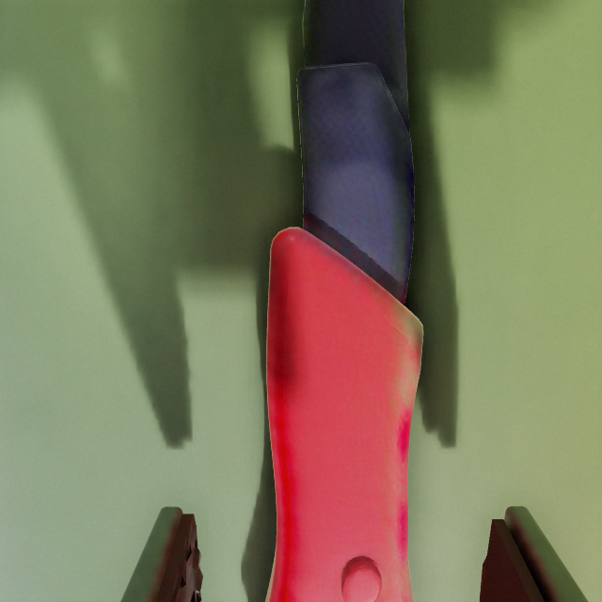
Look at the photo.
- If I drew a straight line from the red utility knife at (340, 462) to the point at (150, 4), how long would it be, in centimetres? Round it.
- About 10 centimetres, straight-line.
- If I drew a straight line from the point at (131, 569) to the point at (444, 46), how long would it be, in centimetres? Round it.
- About 13 centimetres, straight-line.
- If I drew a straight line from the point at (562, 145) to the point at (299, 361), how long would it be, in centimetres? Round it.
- About 7 centimetres, straight-line.
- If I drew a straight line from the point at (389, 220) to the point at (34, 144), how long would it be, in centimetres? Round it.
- About 7 centimetres, straight-line.
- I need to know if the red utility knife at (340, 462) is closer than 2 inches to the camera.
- no
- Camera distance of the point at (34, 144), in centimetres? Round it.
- Roughly 11 centimetres.
